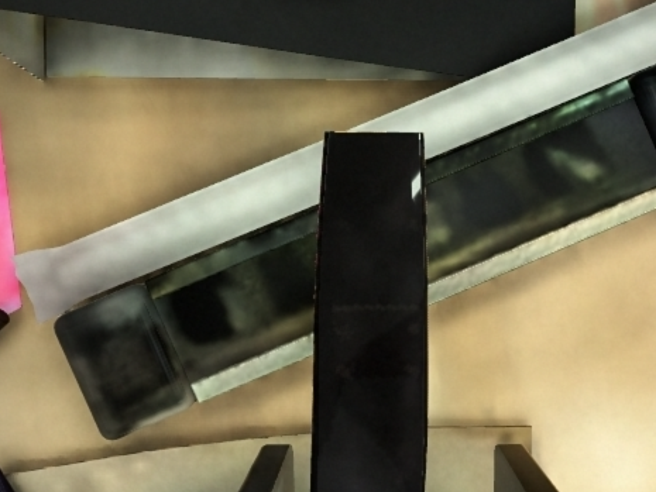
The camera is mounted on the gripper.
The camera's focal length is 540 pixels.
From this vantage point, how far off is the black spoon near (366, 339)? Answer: 95 mm
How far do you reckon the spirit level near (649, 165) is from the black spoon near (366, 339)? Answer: 113 mm
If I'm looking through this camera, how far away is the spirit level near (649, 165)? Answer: 152 mm
